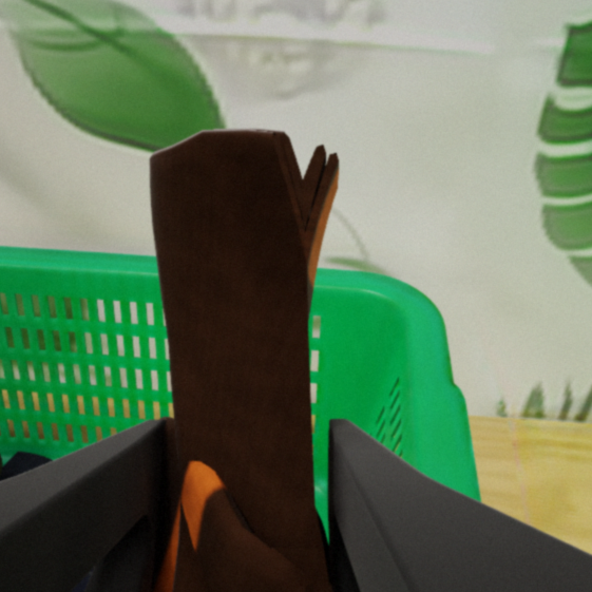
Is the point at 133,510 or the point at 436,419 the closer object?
the point at 133,510

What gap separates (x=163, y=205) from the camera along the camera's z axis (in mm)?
83

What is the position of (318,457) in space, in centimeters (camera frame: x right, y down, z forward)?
(1.1, 8.0, 32.0)

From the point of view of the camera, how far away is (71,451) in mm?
332

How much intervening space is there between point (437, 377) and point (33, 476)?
194 mm

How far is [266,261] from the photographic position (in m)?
0.075

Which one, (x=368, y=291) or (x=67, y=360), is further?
(x=67, y=360)

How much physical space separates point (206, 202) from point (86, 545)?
0.039 meters

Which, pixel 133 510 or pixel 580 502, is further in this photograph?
pixel 580 502

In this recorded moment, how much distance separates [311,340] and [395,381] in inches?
1.89

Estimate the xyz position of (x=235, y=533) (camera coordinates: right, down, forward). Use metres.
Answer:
(-0.007, 0.026, 0.070)

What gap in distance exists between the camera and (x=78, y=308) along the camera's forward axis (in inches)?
11.69

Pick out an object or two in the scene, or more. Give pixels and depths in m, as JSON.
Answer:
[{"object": "brown sock", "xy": [217, 307], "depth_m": 0.078}, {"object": "green plastic basket", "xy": [82, 267], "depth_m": 0.290}]

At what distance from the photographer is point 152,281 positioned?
11.33 inches

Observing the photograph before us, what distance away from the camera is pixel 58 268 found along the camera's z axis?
0.952ft

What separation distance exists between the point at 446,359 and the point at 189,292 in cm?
18.1

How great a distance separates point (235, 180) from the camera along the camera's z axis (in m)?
0.075

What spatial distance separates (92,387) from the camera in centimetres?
31.5
